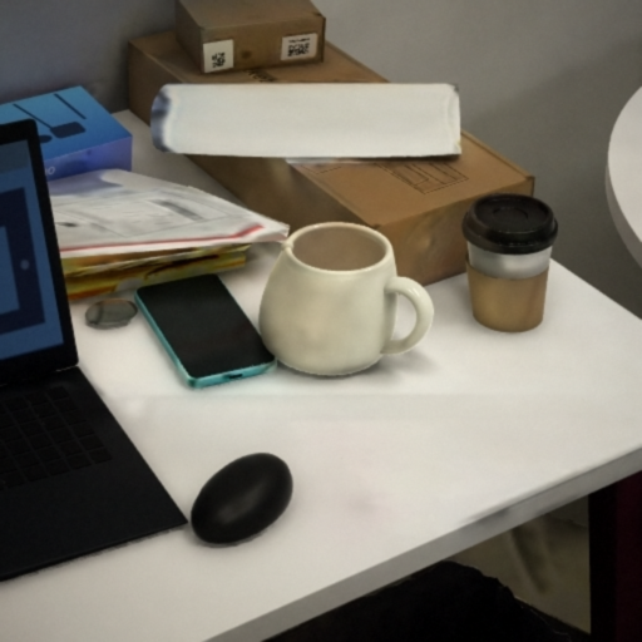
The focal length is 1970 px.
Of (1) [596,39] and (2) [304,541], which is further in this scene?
(1) [596,39]

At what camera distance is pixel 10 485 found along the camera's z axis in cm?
150.7

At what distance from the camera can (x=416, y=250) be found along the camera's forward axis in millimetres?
1765

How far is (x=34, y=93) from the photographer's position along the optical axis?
2.00m

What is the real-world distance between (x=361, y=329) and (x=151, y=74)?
0.50m

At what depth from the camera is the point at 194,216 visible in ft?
5.82

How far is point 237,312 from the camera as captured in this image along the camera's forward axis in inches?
67.98

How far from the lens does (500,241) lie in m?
1.68

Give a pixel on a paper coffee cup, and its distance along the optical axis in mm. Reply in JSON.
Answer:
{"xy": [509, 307], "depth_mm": 1716}

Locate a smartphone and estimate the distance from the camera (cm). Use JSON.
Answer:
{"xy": [225, 337], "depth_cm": 169.1}

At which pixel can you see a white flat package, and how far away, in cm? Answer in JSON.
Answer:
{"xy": [337, 131], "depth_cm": 183.9}

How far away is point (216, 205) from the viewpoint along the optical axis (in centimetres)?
180.2

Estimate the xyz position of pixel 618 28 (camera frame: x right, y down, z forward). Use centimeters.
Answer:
(38.1, -37.5, 251.8)

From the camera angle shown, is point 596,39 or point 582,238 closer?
point 596,39

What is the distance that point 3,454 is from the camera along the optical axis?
154.0cm

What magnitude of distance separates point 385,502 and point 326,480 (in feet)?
0.17

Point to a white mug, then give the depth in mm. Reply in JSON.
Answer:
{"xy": [336, 284], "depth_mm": 1611}

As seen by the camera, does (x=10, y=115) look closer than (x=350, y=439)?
No

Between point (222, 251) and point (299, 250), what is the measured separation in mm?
126

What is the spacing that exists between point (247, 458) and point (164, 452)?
0.294ft

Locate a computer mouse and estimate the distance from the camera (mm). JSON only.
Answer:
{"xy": [227, 518], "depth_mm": 1462}

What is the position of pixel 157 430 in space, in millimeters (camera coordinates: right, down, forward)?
(-132, 89, 1591)
